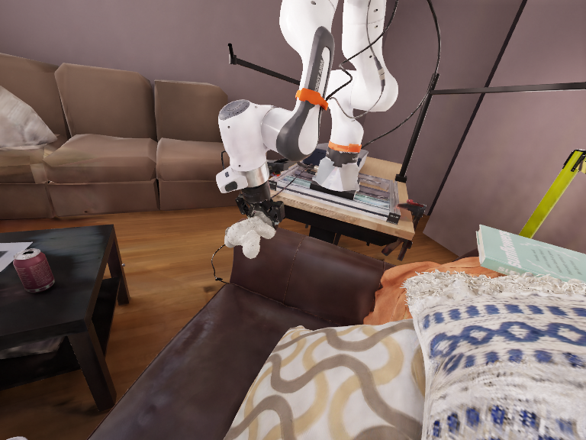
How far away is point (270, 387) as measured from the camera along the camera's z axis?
43.7 cm

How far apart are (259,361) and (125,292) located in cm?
99.6

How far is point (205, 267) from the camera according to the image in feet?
5.331

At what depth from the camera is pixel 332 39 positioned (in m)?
0.496

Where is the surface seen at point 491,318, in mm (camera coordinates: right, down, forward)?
(250, 124, 313)

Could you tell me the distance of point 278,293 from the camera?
0.853 metres

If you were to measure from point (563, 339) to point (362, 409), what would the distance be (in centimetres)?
23.6

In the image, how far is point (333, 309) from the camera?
2.675ft

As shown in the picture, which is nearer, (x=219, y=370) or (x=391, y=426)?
(x=391, y=426)

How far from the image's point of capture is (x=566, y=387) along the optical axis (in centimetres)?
21.7

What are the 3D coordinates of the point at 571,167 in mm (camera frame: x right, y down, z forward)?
(1515, -284, 1352)

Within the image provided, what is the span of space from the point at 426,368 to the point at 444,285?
14.4 cm

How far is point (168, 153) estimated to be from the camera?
2140 mm

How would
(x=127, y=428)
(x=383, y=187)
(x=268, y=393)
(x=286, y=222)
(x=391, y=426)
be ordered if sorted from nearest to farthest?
1. (x=391, y=426)
2. (x=268, y=393)
3. (x=127, y=428)
4. (x=383, y=187)
5. (x=286, y=222)

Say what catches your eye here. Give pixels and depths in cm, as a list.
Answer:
- white stuffed toy [245,233]: 63.5 cm
- red soda can [24,263]: 69.2 cm
- barrier post [553,190]: 142.3 cm

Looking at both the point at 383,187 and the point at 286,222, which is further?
the point at 286,222

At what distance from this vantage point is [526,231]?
1.545 meters

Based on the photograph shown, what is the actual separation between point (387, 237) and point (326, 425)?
0.658 metres
